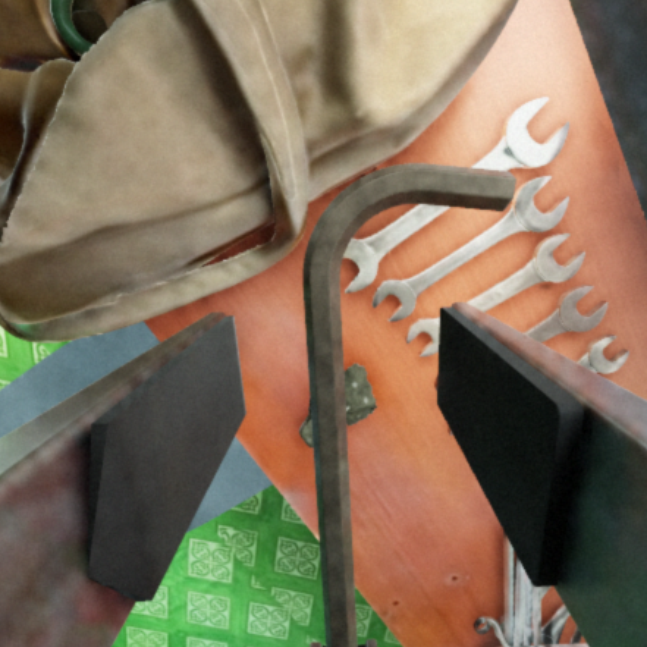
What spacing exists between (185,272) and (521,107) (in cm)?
24.2

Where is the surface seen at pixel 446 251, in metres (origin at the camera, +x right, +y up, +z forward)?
(0.091, 0.051, 0.242)

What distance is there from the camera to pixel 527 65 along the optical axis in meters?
0.207

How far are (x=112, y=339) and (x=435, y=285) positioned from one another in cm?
69.6

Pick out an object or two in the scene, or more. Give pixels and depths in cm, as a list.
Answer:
- long offset ring wrench [508,581]: 30.4 cm
- dark open end wrench [547,327]: 24.7 cm
- large open end wrench [499,159]: 21.7 cm

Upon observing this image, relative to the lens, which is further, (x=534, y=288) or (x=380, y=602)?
(x=380, y=602)

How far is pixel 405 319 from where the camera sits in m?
0.259

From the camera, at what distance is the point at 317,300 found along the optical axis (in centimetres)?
9.9

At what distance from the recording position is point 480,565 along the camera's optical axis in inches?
12.67

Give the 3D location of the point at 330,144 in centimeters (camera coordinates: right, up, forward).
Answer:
(0.6, 9.4, 18.2)

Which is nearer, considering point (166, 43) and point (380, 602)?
point (166, 43)

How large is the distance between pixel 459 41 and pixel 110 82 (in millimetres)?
146

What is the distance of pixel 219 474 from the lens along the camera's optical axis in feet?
2.671

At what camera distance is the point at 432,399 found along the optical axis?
276 mm

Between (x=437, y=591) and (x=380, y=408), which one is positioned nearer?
(x=380, y=408)

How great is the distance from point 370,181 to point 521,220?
7.28 inches

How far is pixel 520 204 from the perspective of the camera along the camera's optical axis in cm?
22.4

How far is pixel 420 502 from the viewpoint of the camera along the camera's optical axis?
0.305 m
